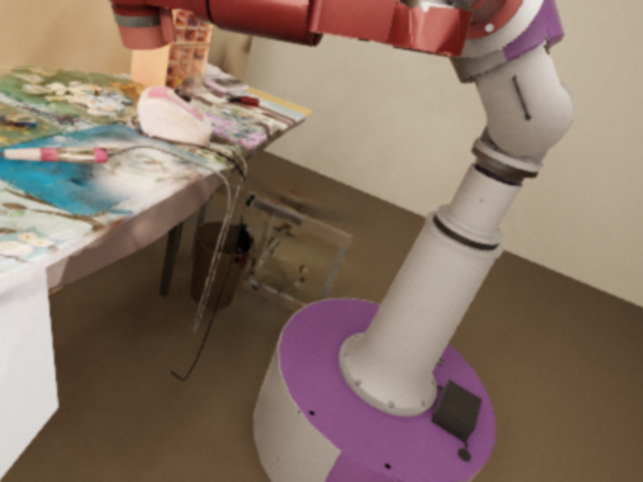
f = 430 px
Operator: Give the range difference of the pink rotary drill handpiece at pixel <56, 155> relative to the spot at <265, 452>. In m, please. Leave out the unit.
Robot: -0.415
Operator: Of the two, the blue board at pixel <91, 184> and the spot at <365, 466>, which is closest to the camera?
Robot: blue board at pixel <91, 184>
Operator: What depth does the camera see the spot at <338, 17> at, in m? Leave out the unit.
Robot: 0.459
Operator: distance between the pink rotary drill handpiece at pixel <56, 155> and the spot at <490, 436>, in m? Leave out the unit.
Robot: 1.040
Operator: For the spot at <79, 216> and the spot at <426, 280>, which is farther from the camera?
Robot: spot at <426, 280>
